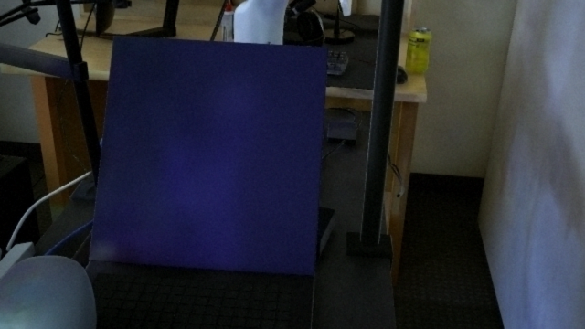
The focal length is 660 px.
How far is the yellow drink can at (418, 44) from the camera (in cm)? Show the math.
Physical span ≈ 13.6 cm
Opposite edges: (415, 73), (421, 27)
Span in the image = √((421 - 415)² + (73 - 27)²) = 46 px
Distance = focal length · physical span / span in the image = 660 · 13.6 / 46 = 195.1 cm
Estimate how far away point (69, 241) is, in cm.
113.0
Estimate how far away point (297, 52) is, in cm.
106.7
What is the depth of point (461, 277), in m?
2.32
